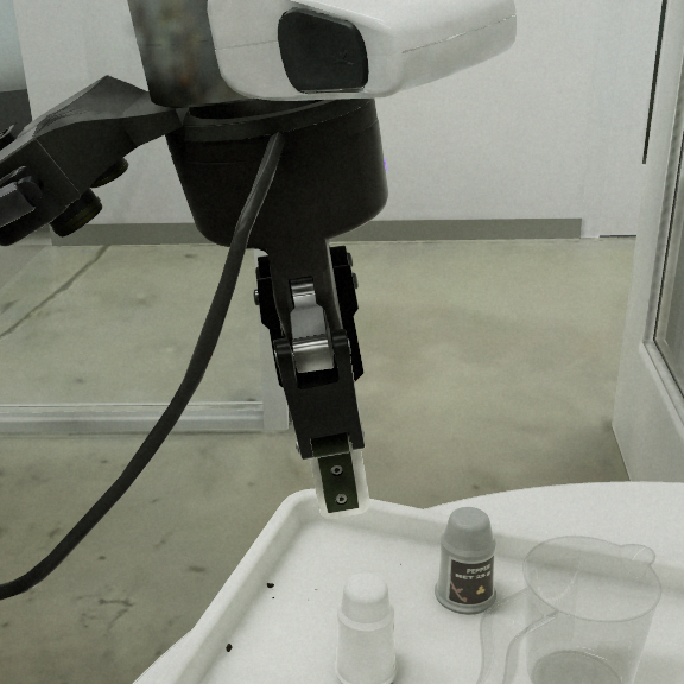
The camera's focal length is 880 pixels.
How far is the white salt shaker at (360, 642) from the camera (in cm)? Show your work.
Real size ≈ 3.7 cm
Edge pixels: (337, 642), (395, 642)
Apparent size = 395 - 337 = 58 px
Depth = focal length · real size / apparent size = 880 · 3.7 / 58 = 56.1 cm
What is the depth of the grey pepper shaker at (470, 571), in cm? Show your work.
Real size ≈ 3.9 cm
Edge pixels: (439, 569), (493, 574)
Apparent size = √((493 - 439)² + (574 - 569)²) = 54 px
Depth = focal length · real size / apparent size = 880 · 3.9 / 54 = 63.6 cm
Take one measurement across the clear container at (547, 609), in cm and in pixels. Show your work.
Real size ≈ 9.6 cm
Edge pixels: (486, 609), (655, 609)
Apparent size = 655 - 486 = 169 px
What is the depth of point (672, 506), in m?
0.76
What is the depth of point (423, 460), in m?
2.21
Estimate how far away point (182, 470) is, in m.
2.19
